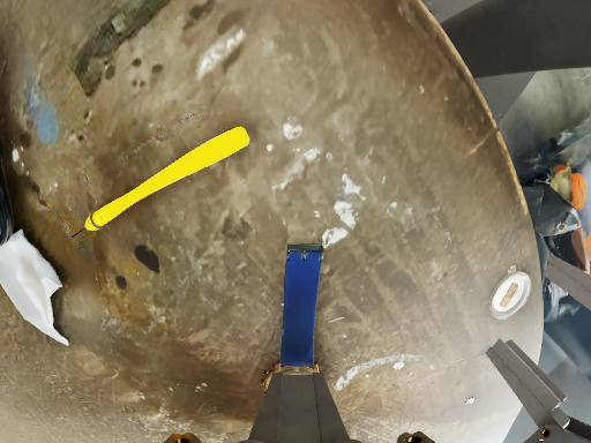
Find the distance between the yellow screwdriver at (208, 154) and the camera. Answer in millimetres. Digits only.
120
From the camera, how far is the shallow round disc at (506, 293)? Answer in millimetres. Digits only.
156
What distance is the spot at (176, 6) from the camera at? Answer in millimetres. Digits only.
106
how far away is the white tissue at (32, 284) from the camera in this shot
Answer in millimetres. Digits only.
150
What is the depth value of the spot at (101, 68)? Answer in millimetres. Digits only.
113
